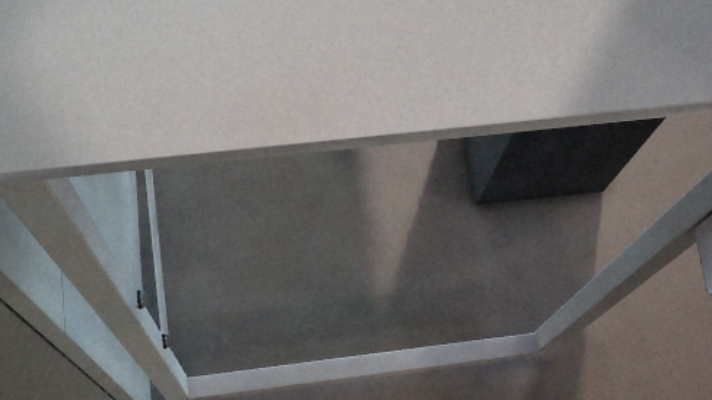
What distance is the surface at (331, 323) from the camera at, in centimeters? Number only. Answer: 116.9
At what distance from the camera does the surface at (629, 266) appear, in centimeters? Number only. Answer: 80.9
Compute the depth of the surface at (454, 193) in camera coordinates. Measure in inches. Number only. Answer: 47.9
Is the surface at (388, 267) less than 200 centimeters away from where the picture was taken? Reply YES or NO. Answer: YES
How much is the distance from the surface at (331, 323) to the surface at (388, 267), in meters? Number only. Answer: 0.082
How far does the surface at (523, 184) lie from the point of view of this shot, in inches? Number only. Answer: 45.6
